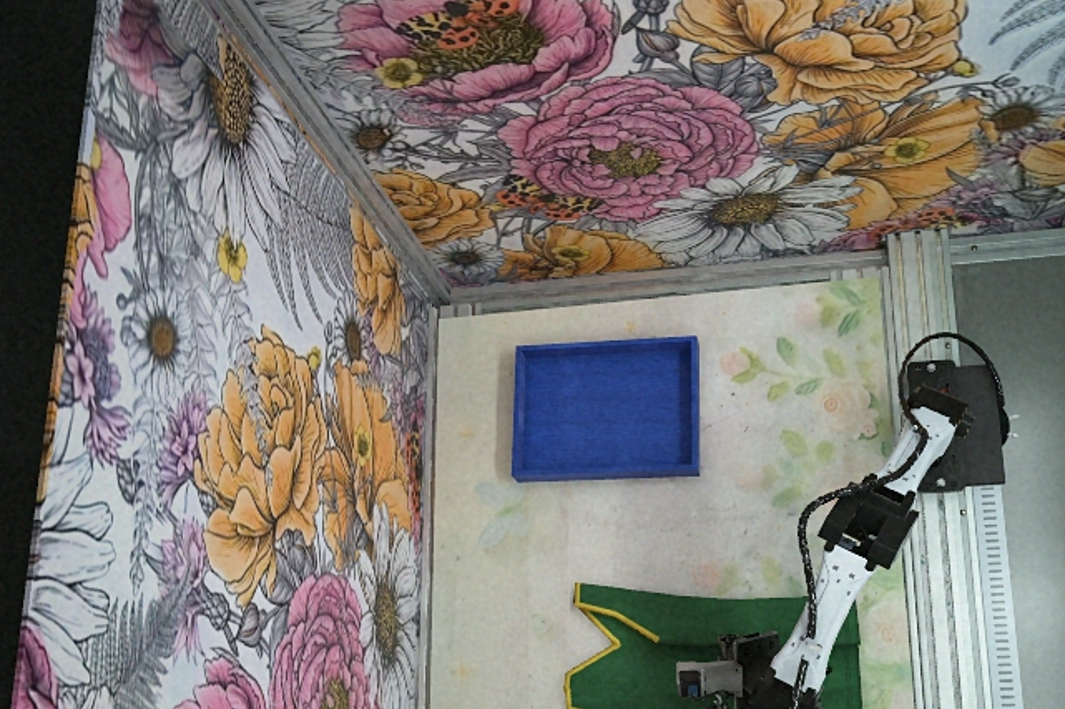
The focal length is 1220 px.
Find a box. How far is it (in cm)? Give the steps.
Location: (567, 419)
Edges: (513, 412), (699, 406)
Size in pixels = sqrt((699 - 513)^2 + (412 - 406)^2) = 186 px
True size: about 28.8 cm
Depth = focal length * true size / size in pixels = 1220 * 28.8 / 186 = 188.9 cm
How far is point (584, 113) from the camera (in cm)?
157.4
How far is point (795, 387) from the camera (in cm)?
186.0
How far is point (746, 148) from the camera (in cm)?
165.5
